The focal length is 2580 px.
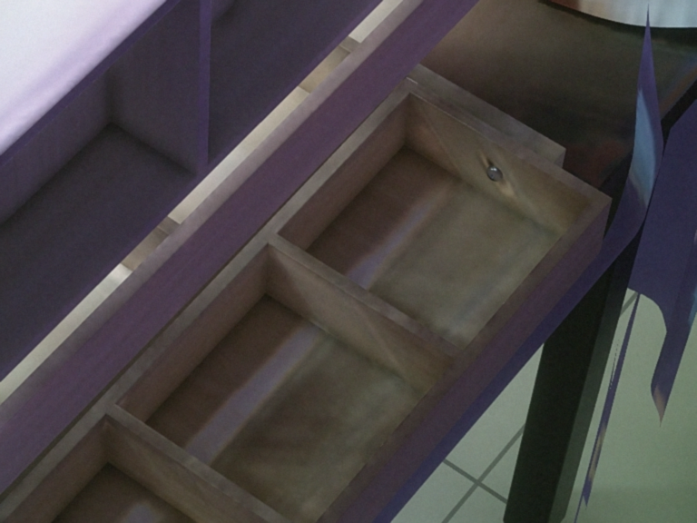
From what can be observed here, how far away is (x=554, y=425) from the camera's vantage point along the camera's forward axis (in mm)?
2007

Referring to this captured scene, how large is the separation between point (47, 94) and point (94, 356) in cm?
19.6

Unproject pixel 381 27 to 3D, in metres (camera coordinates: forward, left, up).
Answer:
(1.183, -0.015, 0.107)

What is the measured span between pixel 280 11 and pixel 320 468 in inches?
11.38

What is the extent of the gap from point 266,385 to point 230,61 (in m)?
0.28

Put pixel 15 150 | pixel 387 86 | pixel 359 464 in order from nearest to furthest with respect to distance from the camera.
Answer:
pixel 15 150, pixel 387 86, pixel 359 464

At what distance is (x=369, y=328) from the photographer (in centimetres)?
133.0

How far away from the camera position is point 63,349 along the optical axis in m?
1.07

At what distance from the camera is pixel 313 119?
45.51 inches

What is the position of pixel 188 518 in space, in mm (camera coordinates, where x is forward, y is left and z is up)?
(1289, 80, -128)

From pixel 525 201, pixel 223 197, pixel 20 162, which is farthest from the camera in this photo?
pixel 525 201

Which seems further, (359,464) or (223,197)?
(359,464)

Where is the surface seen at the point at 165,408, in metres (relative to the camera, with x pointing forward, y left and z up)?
(1.326, 0.094, -0.075)

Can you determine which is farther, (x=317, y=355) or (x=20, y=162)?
(x=317, y=355)

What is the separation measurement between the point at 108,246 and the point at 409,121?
1.341 ft

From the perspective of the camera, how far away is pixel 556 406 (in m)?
1.99

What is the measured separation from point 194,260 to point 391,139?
1.013 feet

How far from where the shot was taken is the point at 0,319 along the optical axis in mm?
1013

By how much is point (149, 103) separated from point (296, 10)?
0.10m

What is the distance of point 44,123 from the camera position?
917 millimetres

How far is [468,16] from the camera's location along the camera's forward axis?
4.914 ft

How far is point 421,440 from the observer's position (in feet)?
4.25

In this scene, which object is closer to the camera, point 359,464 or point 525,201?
point 359,464
